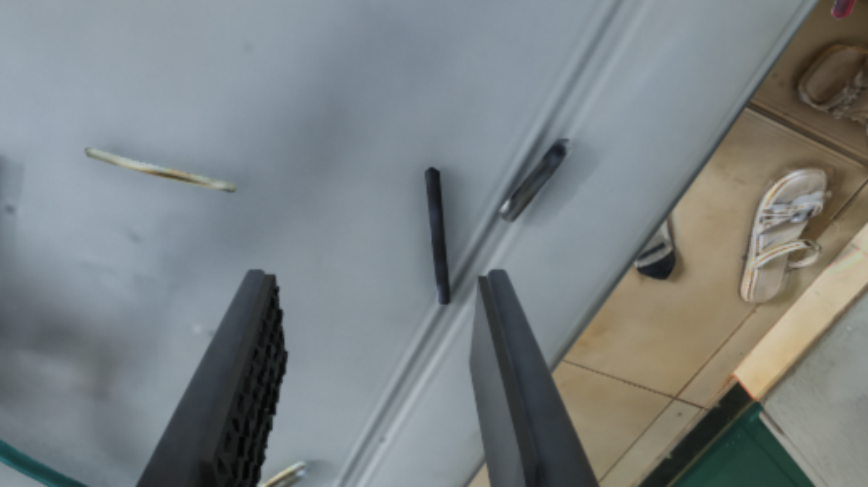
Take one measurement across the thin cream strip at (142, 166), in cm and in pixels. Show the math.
Actual size ≈ 4.2 cm
Edges: (83, 152), (235, 189)
Apparent size = √((235 − 83)² + (189 − 152)²) = 156 px
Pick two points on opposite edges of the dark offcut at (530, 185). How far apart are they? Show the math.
Actual size ≈ 2.9 cm
Edges: (503, 220), (569, 138)
Apparent size = √((569 − 503)² + (220 − 138)²) = 105 px
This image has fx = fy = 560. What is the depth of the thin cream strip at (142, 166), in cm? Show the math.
Distance = focal length × actual size / apparent size = 560 × 4.2 / 156 = 15.1 cm
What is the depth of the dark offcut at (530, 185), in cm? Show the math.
Distance = focal length × actual size / apparent size = 560 × 2.9 / 105 = 15.5 cm
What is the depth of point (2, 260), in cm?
17.6
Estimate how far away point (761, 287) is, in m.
0.996
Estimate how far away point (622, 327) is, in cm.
105.7
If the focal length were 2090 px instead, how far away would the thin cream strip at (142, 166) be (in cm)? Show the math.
Distance = focal length × actual size / apparent size = 2090 × 4.2 / 156 = 56.3 cm
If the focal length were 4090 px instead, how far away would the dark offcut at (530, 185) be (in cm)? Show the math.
Distance = focal length × actual size / apparent size = 4090 × 2.9 / 105 = 113.0 cm
